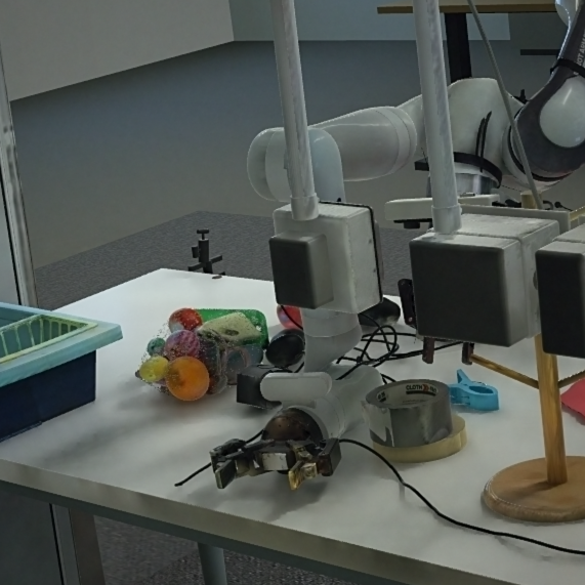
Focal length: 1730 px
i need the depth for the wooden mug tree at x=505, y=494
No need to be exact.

approx. 191 cm

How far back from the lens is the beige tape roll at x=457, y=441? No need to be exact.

approx. 208 cm

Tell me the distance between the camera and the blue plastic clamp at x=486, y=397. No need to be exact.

approx. 220 cm

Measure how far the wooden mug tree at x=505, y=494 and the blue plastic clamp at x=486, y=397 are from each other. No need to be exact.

approx. 30 cm

